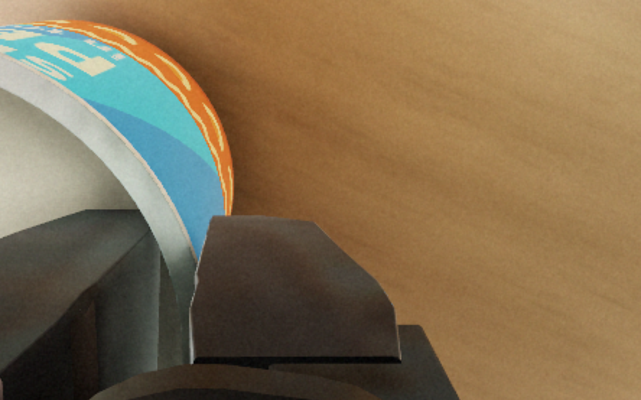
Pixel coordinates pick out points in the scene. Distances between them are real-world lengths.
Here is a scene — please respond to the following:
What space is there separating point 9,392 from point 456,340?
0.140 metres

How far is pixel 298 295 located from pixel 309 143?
108mm

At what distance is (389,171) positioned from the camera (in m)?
0.174

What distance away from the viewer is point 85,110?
8.2 cm

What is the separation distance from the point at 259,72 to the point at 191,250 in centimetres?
8.7

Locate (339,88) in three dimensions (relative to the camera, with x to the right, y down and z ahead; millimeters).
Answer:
(4, -22, 170)

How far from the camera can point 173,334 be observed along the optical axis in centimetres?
10.0

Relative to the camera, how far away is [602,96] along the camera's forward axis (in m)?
0.174

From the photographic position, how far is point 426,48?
0.170 metres

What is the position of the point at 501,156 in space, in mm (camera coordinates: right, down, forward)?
(37, -9, 175)

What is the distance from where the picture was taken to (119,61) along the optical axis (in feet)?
0.402

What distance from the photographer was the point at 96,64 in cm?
11.1

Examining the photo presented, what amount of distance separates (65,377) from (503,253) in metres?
0.131

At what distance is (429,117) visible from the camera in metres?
0.173

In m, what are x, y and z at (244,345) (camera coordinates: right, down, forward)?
(-0.005, 0.010, 0.056)

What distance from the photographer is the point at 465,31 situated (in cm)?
17.0
